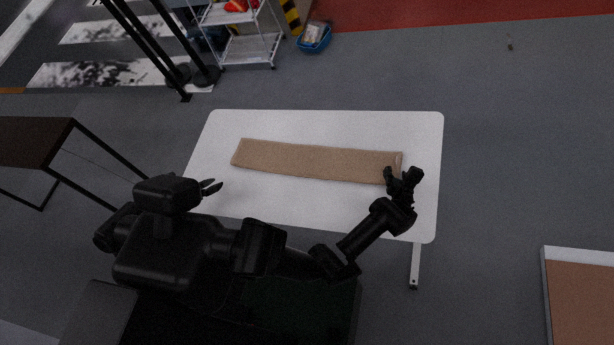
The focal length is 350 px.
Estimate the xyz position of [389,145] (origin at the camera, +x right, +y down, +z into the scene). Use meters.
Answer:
(0.354, -0.115, 1.524)

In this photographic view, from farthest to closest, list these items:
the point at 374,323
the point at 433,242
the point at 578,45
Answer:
1. the point at 578,45
2. the point at 433,242
3. the point at 374,323

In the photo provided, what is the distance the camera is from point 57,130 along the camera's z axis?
208.3cm

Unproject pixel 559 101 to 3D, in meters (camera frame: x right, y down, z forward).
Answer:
(1.611, -0.453, 2.262)

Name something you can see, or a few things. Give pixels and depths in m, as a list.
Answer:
- long beige towel (301, 156): 1.613 m
- blue bin (315, 48): 3.031 m
- rack (266, 48): 2.996 m

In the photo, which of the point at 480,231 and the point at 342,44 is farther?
the point at 342,44

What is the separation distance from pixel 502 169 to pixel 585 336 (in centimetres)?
94.3

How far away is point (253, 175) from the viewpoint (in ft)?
5.404

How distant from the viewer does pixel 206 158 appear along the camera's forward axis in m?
1.781

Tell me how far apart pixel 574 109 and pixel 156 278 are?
2.524 meters

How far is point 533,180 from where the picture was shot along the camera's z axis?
206.1 centimetres

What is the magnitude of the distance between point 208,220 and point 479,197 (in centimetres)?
174.5

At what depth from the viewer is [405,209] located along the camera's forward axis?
116.6cm

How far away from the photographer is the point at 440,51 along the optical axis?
2.740 meters

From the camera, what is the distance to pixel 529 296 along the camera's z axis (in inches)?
70.22

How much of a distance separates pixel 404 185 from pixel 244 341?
75.3 centimetres

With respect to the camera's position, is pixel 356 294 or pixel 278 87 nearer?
pixel 356 294

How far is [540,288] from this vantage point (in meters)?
1.786
